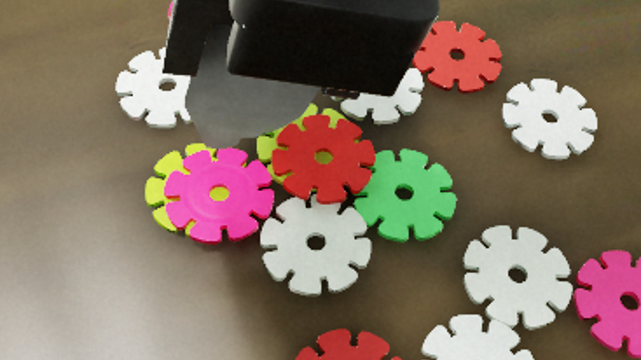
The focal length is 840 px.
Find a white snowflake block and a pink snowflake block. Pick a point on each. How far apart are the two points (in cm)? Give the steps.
White snowflake block: at (299, 264), depth: about 23.8 cm
Pink snowflake block: at (243, 193), depth: about 24.8 cm
Gap in the image plane: about 2.6 cm
Depth gap = 24.8 - 23.8 = 1.0 cm
Straight-line distance = sqrt(gap in the image plane^2 + depth gap^2) = sqrt(2.6^2 + 1.0^2) = 2.8 cm
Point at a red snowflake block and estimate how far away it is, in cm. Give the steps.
Pixel: (344, 166)
Edge pixels: (275, 148), (370, 170)
Size in pixels = sqrt((370 - 275)^2 + (170 - 148)^2) = 98 px
True size: about 3.0 cm
Distance from the camera = focal length * true size / size in pixels = 840 * 3.0 / 98 = 25.7 cm
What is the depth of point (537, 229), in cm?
25.7
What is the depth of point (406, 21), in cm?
10.6
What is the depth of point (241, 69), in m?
0.11
